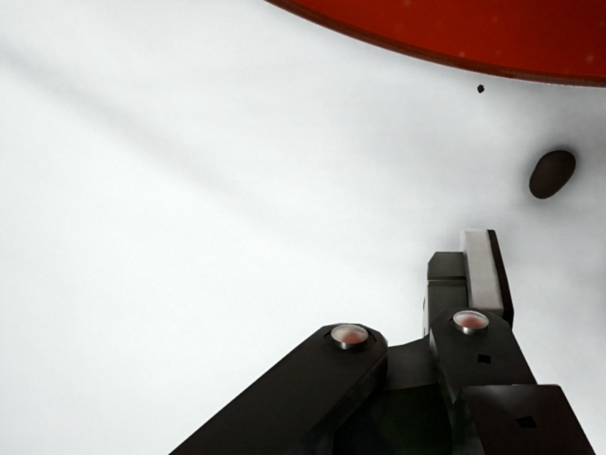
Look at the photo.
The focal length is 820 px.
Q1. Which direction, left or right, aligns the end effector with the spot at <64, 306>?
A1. Left

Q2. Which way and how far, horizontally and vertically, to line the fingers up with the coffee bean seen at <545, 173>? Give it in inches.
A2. 0.0 inches left, then 0.7 inches up

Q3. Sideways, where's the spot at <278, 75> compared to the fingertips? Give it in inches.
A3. 2.3 inches left

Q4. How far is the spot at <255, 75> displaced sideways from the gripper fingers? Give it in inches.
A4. 2.4 inches left

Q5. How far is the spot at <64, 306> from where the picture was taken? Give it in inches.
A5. 8.3 inches

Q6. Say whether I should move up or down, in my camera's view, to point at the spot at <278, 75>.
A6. Up

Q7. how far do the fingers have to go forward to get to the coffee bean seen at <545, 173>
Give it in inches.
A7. 0.5 inches

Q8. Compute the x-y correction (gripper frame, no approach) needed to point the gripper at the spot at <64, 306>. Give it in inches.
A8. 4.6 inches left, then 1.0 inches down

